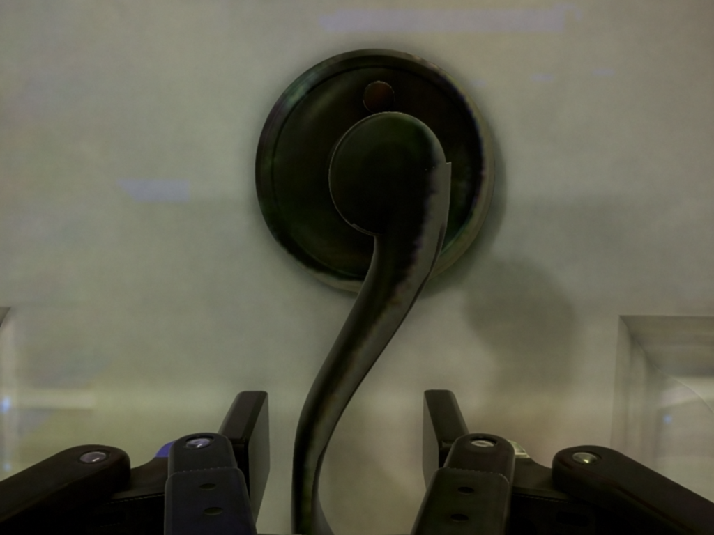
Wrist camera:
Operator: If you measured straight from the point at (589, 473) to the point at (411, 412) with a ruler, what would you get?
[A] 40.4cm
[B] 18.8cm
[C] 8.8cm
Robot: [C] 8.8cm
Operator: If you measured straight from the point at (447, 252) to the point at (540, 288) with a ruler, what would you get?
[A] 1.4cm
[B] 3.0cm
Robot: [B] 3.0cm
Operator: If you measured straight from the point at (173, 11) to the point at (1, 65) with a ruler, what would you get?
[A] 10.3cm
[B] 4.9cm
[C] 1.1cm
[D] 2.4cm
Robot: [B] 4.9cm
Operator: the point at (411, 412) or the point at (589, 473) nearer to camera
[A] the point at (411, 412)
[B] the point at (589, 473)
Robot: [B] the point at (589, 473)
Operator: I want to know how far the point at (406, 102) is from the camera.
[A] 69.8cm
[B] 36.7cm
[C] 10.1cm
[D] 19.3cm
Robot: [D] 19.3cm
